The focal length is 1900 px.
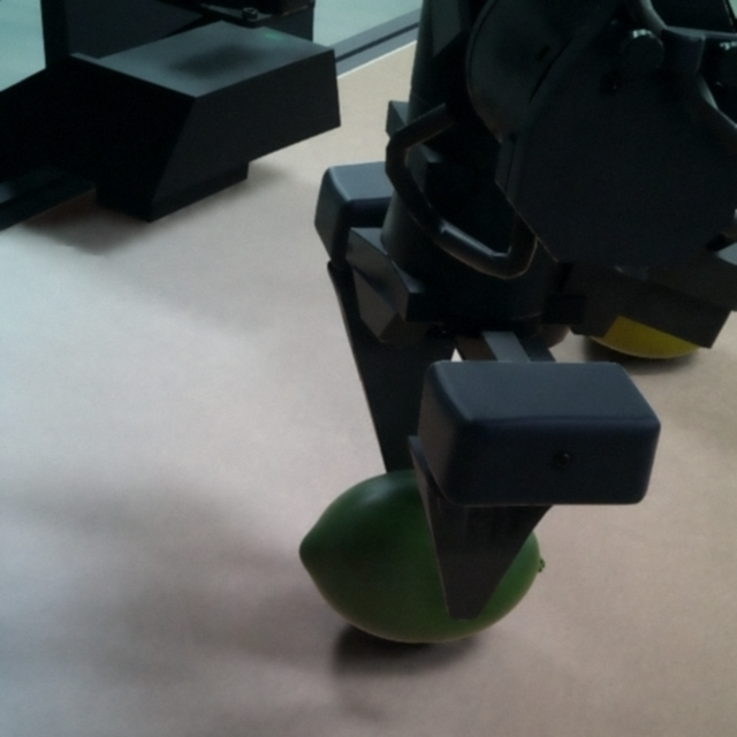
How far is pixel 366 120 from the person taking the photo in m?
1.12

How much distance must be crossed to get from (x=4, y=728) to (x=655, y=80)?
277 millimetres

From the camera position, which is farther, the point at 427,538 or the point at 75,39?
the point at 75,39

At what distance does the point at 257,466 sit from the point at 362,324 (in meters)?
0.12

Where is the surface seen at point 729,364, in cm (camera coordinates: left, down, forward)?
(-16.6, -0.2, 87.6)

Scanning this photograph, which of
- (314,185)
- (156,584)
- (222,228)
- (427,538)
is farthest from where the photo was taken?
(314,185)

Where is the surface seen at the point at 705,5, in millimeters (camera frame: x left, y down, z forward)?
(-79, -85, 447)

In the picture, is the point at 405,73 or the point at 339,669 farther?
the point at 405,73

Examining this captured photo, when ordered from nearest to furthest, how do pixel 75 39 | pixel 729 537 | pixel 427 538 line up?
pixel 427 538 < pixel 729 537 < pixel 75 39

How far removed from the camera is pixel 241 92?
91.3 centimetres

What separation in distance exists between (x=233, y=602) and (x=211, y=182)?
373mm

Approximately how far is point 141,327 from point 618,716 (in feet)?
1.01

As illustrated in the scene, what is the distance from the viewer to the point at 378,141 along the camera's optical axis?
3.583 feet

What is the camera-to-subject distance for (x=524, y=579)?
2.050 feet

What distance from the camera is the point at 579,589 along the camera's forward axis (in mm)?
684

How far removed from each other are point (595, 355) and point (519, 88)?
0.41 m

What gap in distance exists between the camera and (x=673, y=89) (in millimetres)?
455

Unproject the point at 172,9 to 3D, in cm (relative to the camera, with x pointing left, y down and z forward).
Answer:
(20.2, -36.8, 195.6)

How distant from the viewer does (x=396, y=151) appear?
1.697ft

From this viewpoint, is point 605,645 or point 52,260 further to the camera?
point 52,260

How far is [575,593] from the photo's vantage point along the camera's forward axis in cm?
68.1

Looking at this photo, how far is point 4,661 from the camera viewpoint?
0.60 meters

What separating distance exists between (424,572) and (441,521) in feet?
0.18
